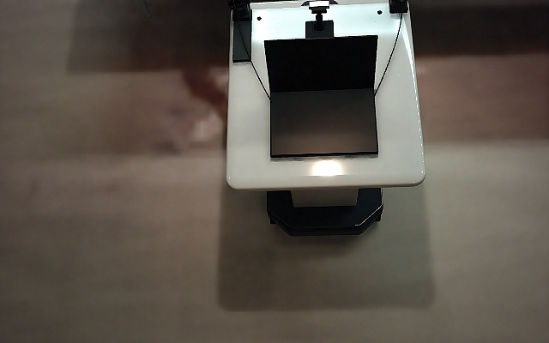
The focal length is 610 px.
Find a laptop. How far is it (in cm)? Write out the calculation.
Location: (301, 71)
Edges: (320, 37), (324, 156)
Apparent size = √((324 - 320)² + (156 - 37)²) = 119 px
True size ≈ 40.5 cm
Distance from the camera = focal length · true size / apparent size = 610 · 40.5 / 119 = 207.6 cm
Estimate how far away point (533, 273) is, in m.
2.667
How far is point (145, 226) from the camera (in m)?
2.896
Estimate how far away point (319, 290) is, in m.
2.716
